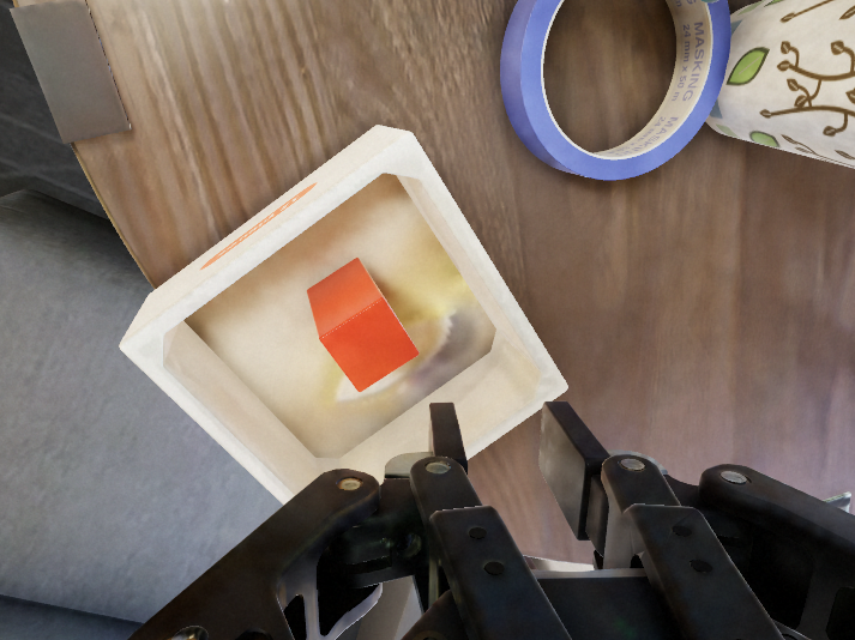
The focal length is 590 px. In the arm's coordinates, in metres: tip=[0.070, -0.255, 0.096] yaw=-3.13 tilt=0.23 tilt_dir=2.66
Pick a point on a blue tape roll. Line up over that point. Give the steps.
Blue tape roll: pixel (521, 85)
Spot straight below the gripper: (400, 297)
Offset right in the picture ≈ 0.048 m
Offset up in the picture ≈ 0.093 m
Picture right, in the arm's axes = (cos(yaw), sin(yaw)) = (cos(-3.13), sin(-3.13)) = (-1.000, -0.012)
Picture up, in the arm's axes = (-sin(yaw), cos(yaw)) = (0.012, -1.000)
Move = offset right × picture right + offset up × picture up = 0.048 × (-1.000, -0.012) + 0.093 × (0.012, -1.000) = (-0.047, -0.094) m
Target = tip + move = (0.070, -0.255) + (-0.047, -0.094) = (0.023, -0.349) m
Distance to move = √((-0.047)² + (-0.094)²) = 0.105 m
Lined up before the move (within 0.02 m)? 0.105 ≥ 0.02, so no
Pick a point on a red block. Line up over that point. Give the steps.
Red block: pixel (347, 330)
Spot straight below the gripper: (400, 297)
Offset right in the picture ≈ -0.034 m
Offset up in the picture ≈ 0.010 m (as if seen from straight overhead; perspective puts the point's pixel below the landing spot)
Picture right, in the arm's axes = (cos(yaw), sin(yaw)) = (cos(-3.13), sin(-3.13)) = (-1.000, -0.012)
Picture up, in the arm's axes = (-sin(yaw), cos(yaw)) = (0.012, -1.000)
Move = offset right × picture right + offset up × picture up = -0.034 × (-1.000, -0.012) + 0.010 × (0.012, -1.000) = (0.034, -0.010) m
Target = tip + move = (0.070, -0.255) + (0.034, -0.010) = (0.104, -0.265) m
Distance to move = √(0.034² + (-0.010)²) = 0.035 m
Lined up before the move (within 0.02 m)? 0.035 ≥ 0.02, so no
